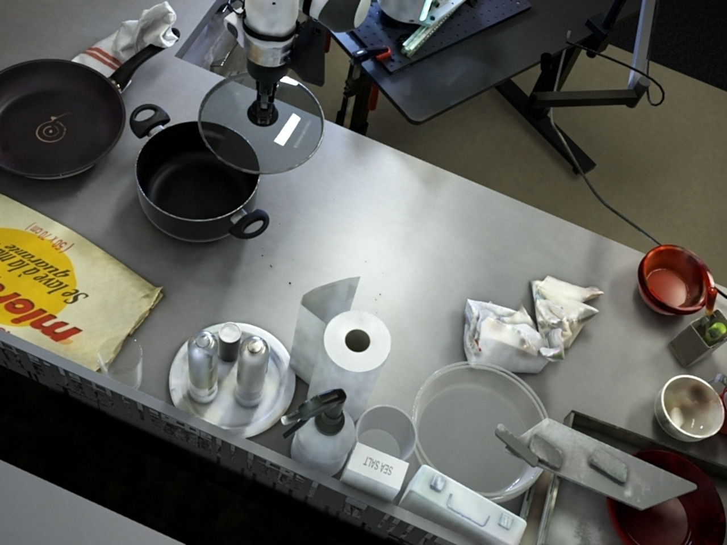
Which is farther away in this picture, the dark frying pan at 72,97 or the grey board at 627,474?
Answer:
dark frying pan
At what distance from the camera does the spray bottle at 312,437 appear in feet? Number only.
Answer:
4.6
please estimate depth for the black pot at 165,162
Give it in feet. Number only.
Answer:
5.8
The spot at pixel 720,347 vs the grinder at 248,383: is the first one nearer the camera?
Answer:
no
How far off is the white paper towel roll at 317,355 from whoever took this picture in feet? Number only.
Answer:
4.8
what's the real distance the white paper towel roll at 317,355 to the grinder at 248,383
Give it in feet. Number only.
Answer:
0.4
